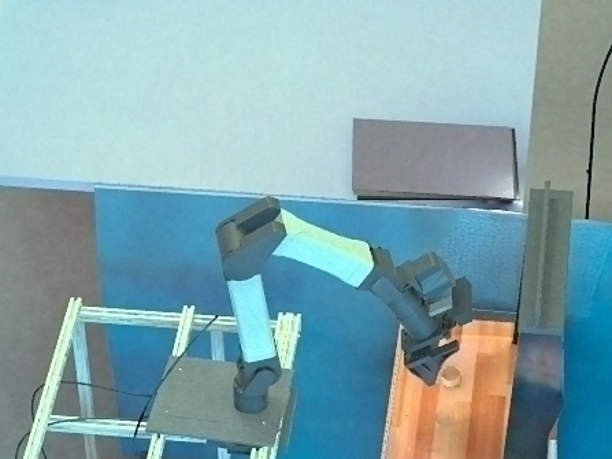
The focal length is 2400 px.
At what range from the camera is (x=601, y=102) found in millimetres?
5768

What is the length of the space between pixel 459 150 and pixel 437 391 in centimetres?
49.7

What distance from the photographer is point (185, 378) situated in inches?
166.04

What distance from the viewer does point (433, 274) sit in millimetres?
4019

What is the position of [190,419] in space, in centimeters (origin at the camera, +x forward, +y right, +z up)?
(414.4, -19.9, -32.9)

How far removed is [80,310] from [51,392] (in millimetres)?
228

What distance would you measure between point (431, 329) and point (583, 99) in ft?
5.974

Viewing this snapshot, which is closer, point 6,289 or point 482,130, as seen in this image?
point 482,130

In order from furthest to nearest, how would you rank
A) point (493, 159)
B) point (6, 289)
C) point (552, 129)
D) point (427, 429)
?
point (552, 129) → point (6, 289) → point (493, 159) → point (427, 429)

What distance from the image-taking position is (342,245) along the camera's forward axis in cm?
395.5

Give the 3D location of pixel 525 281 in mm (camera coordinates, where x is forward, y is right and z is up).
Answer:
(3956, 362, -86)

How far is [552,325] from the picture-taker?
387.6 cm

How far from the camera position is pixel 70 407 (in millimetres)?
5028

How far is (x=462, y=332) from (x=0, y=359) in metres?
1.203

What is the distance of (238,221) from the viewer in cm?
392.4

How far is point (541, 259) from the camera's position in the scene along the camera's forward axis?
3.946m

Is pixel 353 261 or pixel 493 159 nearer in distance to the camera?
pixel 353 261

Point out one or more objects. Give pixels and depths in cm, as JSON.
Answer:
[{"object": "greyish-purple flat rectangle", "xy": [442, 152], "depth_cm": 450.6}]
